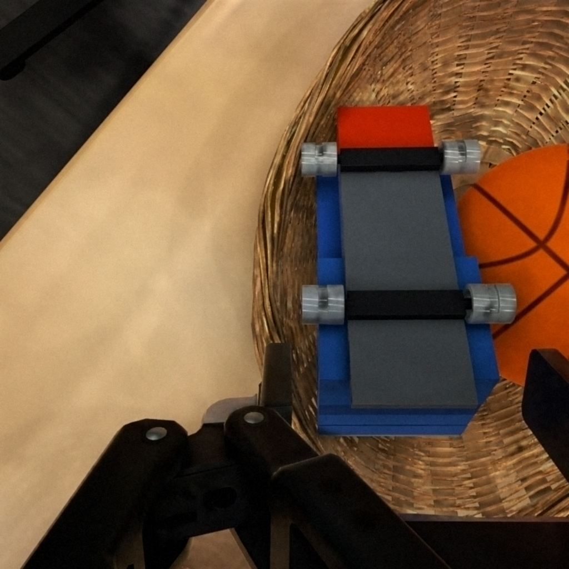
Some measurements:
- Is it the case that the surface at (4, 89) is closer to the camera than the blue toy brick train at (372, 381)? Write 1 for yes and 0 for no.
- 0
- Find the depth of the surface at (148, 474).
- Roughly 10.0 centimeters.
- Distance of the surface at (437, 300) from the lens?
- Estimated at 16.5 centimeters.
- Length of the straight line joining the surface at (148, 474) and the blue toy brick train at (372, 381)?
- I'd say 7.3 centimeters.
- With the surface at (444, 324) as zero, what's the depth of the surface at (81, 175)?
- 7.5 centimeters, approximately.
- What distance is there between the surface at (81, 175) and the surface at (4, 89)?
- About 111.7 centimeters, straight-line.
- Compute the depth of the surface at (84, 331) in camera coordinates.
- It's roughly 24.1 centimeters from the lens.
